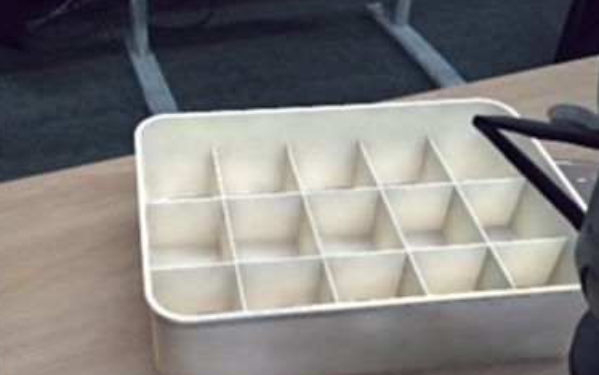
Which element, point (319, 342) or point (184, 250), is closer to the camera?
point (319, 342)

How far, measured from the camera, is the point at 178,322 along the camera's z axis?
402 mm

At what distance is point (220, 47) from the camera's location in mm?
2048

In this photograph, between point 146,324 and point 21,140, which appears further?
point 21,140

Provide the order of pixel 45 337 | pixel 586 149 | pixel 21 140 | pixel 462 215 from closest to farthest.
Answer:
pixel 45 337
pixel 462 215
pixel 586 149
pixel 21 140

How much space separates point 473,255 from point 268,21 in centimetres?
176.3

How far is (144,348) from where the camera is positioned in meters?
0.478

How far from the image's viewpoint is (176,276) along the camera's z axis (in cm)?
47.3

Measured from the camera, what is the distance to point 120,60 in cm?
194.9

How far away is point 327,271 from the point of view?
47.9cm

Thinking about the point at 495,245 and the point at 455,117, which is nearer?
the point at 495,245

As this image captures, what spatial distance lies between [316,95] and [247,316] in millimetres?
1529

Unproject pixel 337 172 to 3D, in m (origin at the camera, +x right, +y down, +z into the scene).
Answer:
(0.029, -0.012, 0.607)

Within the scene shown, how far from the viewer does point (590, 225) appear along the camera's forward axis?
21.1 cm

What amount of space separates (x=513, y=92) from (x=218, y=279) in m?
0.407

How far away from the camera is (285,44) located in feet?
6.869

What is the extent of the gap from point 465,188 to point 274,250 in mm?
146

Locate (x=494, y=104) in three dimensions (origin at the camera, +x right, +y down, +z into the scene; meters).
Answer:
(0.148, -0.063, 0.594)

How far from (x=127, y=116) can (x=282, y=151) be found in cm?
124.8

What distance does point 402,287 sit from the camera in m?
0.513

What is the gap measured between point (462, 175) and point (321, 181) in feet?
0.389

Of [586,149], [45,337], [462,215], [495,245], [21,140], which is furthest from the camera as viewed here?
[21,140]

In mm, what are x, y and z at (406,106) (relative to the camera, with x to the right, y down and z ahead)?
(80, -62, 582)
